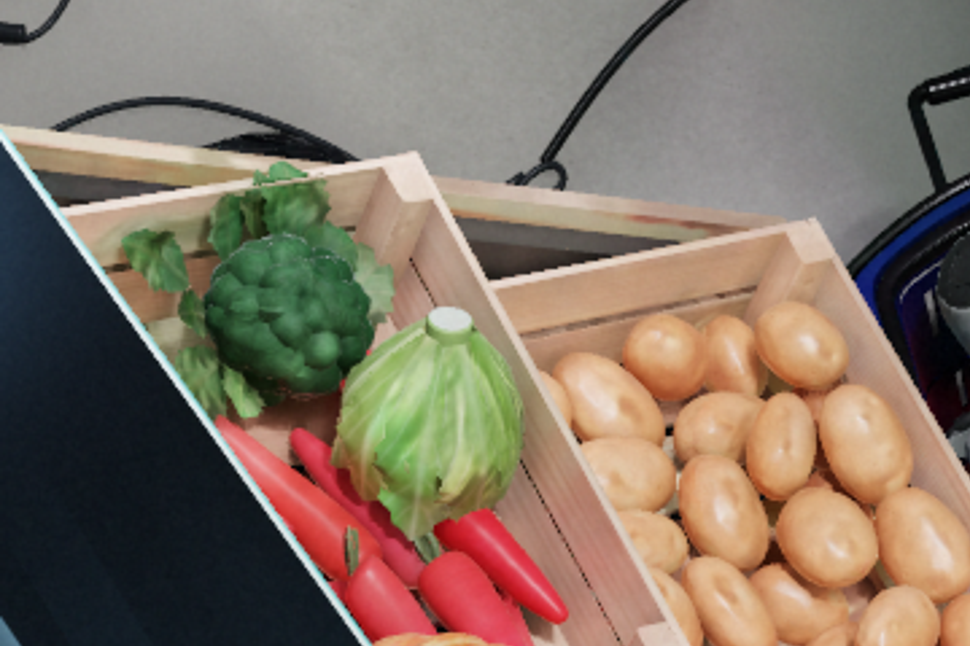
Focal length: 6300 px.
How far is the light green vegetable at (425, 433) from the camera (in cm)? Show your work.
Real span ≈ 12.9 cm
Endpoints: (356, 489), (509, 367)
Span in pixels = √((509 - 356)² + (489 - 367)²) = 196 px
Depth = focal length · real span / span in pixels = 6300 · 12.9 / 196 = 414.6 cm
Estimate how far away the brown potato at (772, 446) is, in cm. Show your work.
Real span ≈ 5.0 cm
Endpoints: (747, 446), (816, 446)
Span in pixels = 816 - 747 = 69 px
Depth = focal length · real span / span in pixels = 6300 · 5.0 / 69 = 456.5 cm
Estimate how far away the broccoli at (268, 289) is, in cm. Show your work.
Real span ≈ 14.8 cm
Endpoints: (222, 196), (321, 395)
Span in pixels = √((321 - 222)² + (395 - 196)²) = 222 px
Depth = focal length · real span / span in pixels = 6300 · 14.8 / 222 = 420.0 cm
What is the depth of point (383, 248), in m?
4.239
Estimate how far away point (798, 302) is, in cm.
458.6
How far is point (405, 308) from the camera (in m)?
4.276
